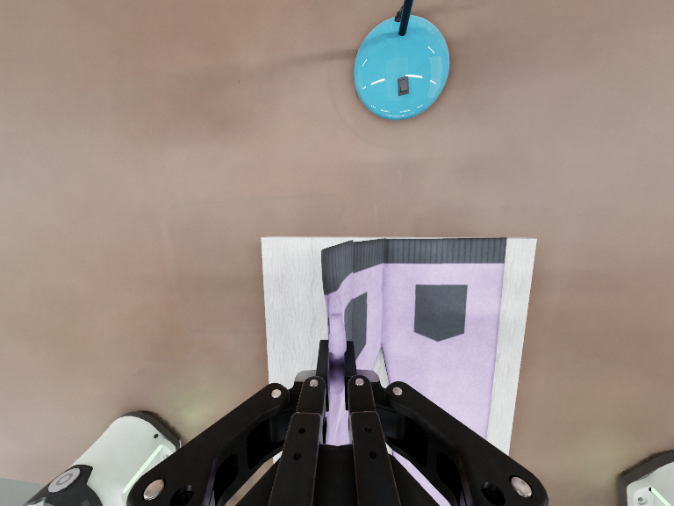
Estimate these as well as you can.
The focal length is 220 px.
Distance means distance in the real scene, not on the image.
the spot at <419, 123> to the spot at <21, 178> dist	77 cm.
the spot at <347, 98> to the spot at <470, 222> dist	29 cm.
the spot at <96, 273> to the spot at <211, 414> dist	38 cm.
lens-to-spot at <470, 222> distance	36 cm.
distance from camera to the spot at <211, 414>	47 cm.
